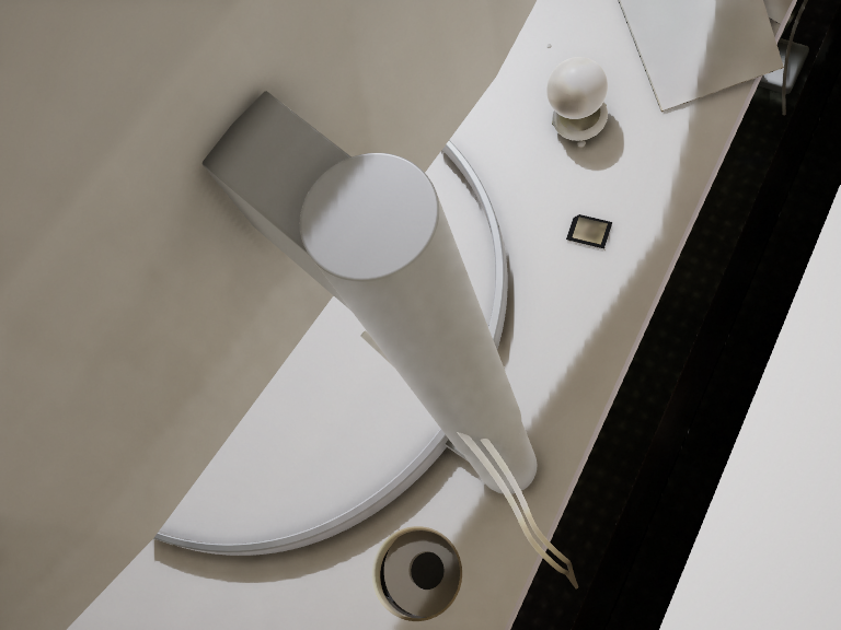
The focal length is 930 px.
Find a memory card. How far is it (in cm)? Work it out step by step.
Pixel: (594, 229)
Edges: (570, 226), (608, 235)
Size in pixels = sqrt((608 - 570)^2 + (235 - 226)^2) = 39 px
Physical size: about 3.2 cm
Depth = focal length * physical size / size in pixels = 930 * 3.2 / 39 = 76.3 cm
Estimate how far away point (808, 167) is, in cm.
157.7
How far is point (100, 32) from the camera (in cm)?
30.3
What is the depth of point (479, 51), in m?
0.524
